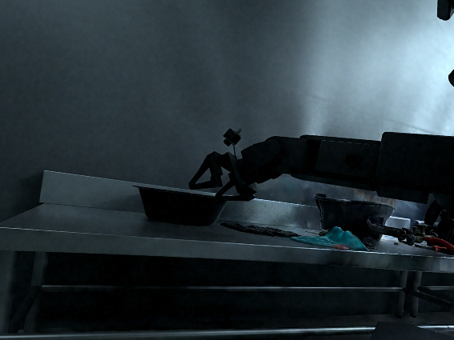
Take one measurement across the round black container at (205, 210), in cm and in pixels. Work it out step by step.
True size ≈ 25.8 cm
Edges: (142, 203), (220, 213)
Size in pixels = sqrt((220 - 142)^2 + (213 - 203)^2) = 79 px
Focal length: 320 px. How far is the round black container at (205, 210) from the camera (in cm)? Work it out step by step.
Depth = focal length * true size / size in pixels = 320 * 25.8 / 79 = 104.5 cm
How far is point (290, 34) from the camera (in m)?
1.547
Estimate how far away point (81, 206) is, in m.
1.194
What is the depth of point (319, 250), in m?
0.888
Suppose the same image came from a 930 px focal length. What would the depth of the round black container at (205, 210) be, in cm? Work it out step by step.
Depth = focal length * true size / size in pixels = 930 * 25.8 / 79 = 303.7 cm
